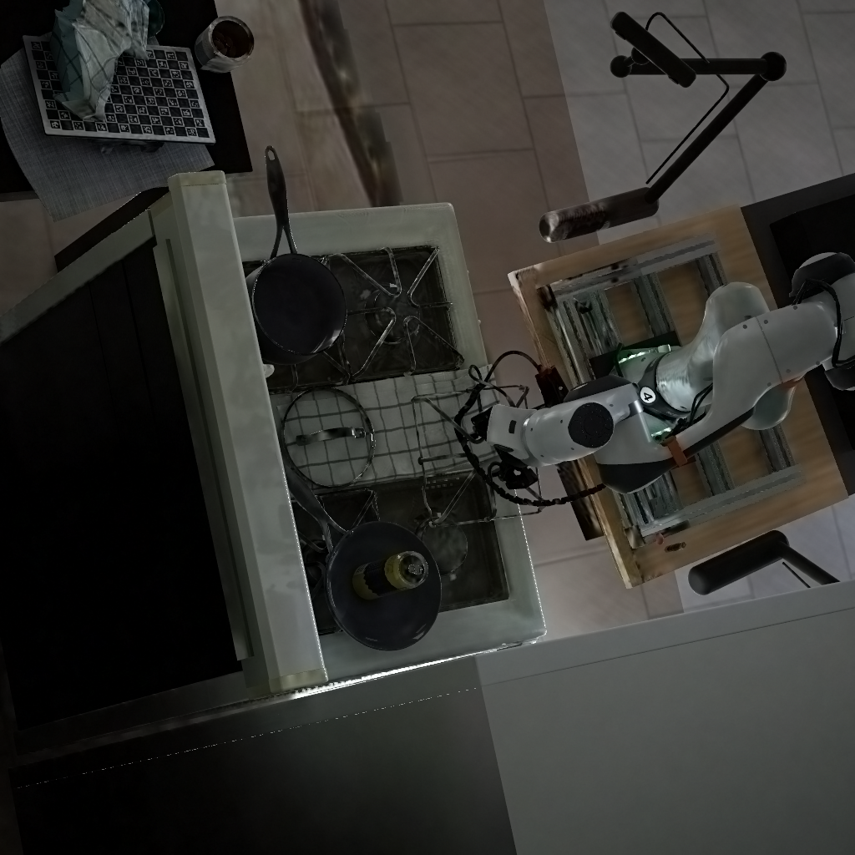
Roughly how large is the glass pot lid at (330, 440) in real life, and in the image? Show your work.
Physical size ≈ 16.8 cm
Edges: (292, 401), (364, 474)
Size in pixels = √((364 − 292)² + (474 − 401)²) = 103 px
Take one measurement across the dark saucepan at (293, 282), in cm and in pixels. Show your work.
Physical size ≈ 34.3 cm
Edges: (266, 147), (309, 358)
Size in pixels = √((309 − 266)² + (358 − 147)²) = 215 px
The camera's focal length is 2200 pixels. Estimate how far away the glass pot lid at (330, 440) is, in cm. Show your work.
Distance from the camera = focal length × physical size ÷ size in pixels = 2200 × 16.8 ÷ 103 = 358.8 cm
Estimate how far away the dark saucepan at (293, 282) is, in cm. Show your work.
Distance from the camera = focal length × physical size ÷ size in pixels = 2200 × 34.3 ÷ 215 = 351.0 cm
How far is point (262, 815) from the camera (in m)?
3.195
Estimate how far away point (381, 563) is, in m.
3.397
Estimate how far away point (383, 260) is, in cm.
369.3
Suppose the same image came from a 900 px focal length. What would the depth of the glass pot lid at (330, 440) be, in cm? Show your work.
Distance from the camera = focal length × physical size ÷ size in pixels = 900 × 16.8 ÷ 103 = 146.8 cm
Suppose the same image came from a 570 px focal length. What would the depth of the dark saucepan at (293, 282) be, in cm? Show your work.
Distance from the camera = focal length × physical size ÷ size in pixels = 570 × 34.3 ÷ 215 = 90.9 cm
